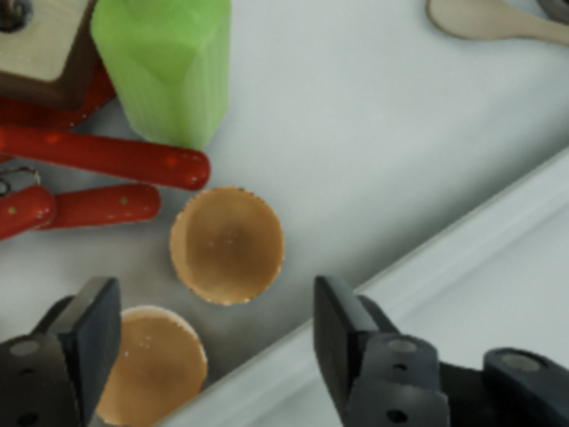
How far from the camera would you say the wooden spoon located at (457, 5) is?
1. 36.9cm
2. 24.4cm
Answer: 2
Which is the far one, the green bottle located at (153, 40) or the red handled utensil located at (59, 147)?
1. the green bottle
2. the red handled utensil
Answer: 2
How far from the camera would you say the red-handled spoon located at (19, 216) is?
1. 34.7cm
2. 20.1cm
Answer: 2
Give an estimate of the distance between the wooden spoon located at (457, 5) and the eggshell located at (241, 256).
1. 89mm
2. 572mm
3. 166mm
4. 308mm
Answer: 3
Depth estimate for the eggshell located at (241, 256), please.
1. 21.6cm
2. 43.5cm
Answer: 1
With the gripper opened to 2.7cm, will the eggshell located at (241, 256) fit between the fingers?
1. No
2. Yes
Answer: 1
